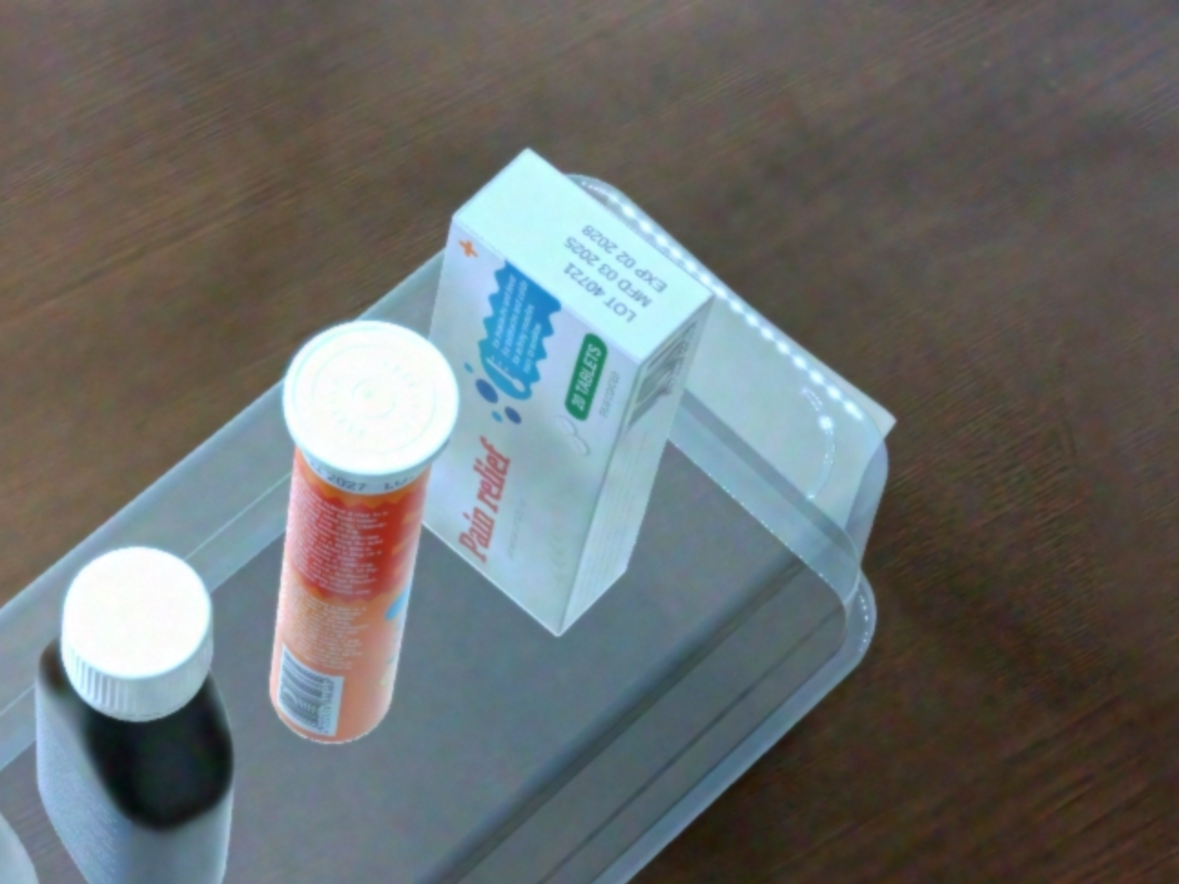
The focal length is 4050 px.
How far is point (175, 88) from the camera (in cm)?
110.1
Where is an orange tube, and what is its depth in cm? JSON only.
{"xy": [343, 638], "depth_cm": 85.8}
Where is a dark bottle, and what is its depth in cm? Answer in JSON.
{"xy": [117, 821], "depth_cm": 83.3}
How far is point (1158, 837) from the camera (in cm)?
102.6
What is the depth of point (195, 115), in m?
1.097
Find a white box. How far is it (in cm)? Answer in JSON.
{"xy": [529, 296], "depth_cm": 83.1}
